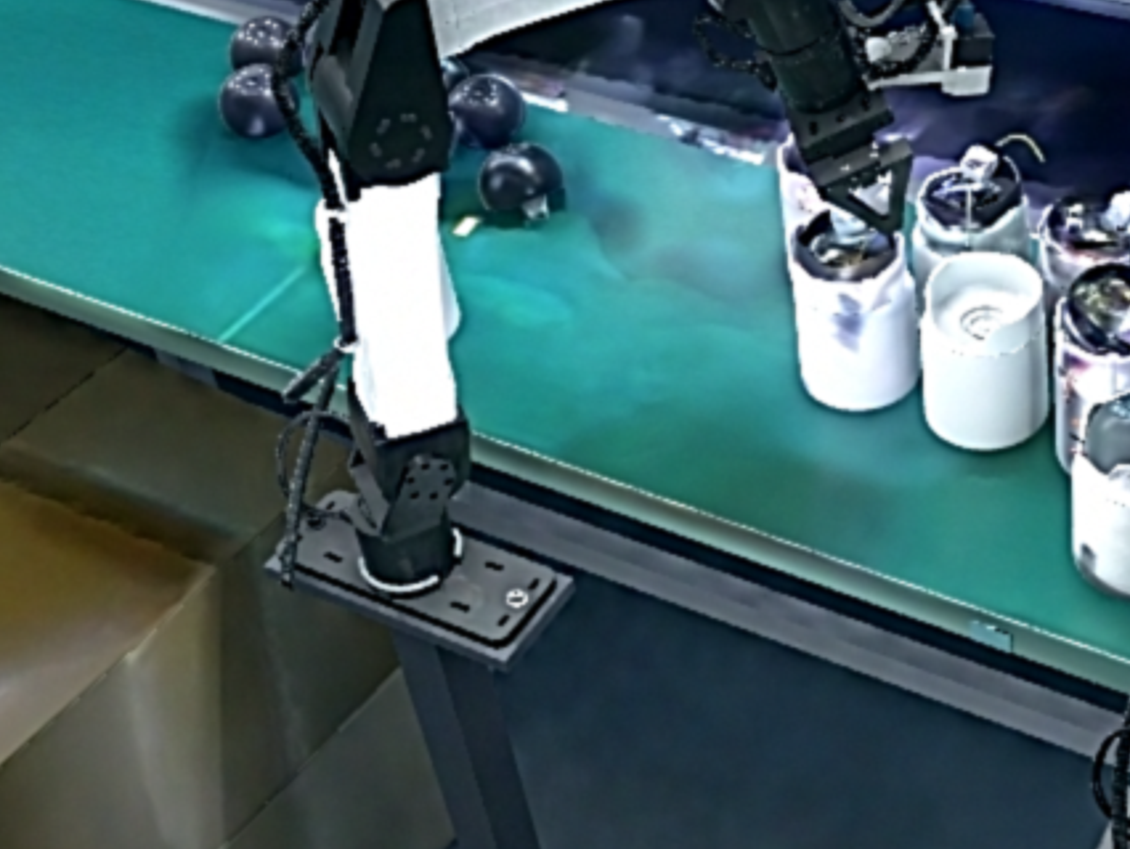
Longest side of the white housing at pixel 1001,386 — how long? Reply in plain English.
It's 0.14 m long.
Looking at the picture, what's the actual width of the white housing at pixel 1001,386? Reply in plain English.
Best guess: 0.09 m.
